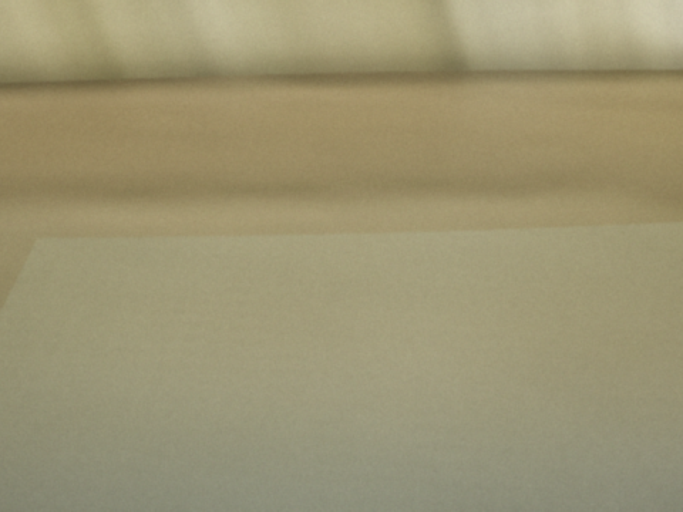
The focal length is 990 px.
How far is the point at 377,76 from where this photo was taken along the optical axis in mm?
143

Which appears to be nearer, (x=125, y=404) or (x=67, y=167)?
(x=125, y=404)

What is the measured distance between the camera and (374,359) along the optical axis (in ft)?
0.259

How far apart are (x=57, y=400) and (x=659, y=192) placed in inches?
2.60

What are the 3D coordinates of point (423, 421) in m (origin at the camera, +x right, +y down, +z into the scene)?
(0.006, 0.012, 0.071)

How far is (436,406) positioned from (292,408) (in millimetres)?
11

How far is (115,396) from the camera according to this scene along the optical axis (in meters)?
0.074

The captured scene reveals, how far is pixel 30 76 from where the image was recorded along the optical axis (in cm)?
14.5

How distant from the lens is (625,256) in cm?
9.3

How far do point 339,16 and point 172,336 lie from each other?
0.076 meters

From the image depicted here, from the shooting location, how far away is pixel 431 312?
85 mm

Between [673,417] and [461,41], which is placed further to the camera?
[461,41]

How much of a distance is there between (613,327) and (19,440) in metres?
0.048

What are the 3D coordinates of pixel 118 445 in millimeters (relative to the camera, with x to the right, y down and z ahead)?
(-16, 13, 69)

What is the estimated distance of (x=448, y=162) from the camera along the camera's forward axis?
115 millimetres

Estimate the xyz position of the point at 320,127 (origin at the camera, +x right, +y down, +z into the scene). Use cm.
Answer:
(-0.3, -1.6, 12.5)

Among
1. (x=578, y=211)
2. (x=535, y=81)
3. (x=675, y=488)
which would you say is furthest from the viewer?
(x=535, y=81)

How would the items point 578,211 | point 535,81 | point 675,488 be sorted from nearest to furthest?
point 675,488 → point 578,211 → point 535,81

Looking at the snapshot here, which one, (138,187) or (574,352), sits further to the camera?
(138,187)

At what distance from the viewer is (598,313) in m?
0.084

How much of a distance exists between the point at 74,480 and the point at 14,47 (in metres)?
0.095

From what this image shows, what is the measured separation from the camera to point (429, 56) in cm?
14.7

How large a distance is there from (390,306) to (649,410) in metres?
0.024
